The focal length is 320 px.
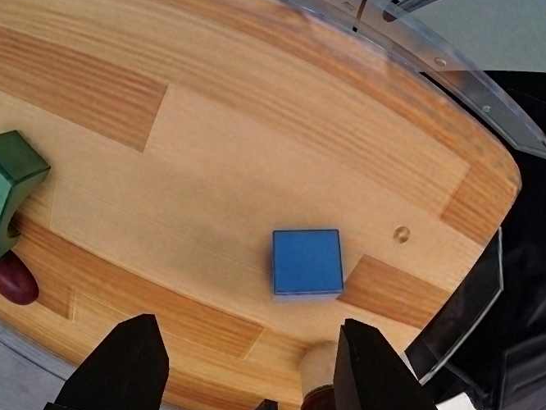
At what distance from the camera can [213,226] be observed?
136 millimetres

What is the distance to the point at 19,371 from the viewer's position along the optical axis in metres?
0.143

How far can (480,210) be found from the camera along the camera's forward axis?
0.135m

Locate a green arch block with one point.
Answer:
(10, 161)

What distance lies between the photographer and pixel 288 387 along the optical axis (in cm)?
17.7

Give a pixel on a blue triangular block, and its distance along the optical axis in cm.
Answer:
[298,278], 12.7 cm

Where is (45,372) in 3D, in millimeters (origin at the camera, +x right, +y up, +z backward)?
(-155, -113, -156)

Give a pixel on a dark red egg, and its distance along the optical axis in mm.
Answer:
[6, 284], 133 mm

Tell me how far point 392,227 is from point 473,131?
0.059 metres

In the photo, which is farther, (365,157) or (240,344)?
(240,344)

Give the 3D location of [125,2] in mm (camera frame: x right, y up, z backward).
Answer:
(-59, 83, -101)

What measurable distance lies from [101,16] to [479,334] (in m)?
0.350

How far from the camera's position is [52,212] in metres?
0.133

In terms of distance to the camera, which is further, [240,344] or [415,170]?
[240,344]

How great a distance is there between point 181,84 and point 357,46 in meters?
0.070

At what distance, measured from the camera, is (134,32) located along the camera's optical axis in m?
0.106

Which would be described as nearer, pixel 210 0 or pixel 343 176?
pixel 210 0

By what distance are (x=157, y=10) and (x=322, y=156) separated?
89 mm

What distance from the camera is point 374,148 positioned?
0.125m

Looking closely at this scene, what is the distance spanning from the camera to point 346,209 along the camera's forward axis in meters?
0.134
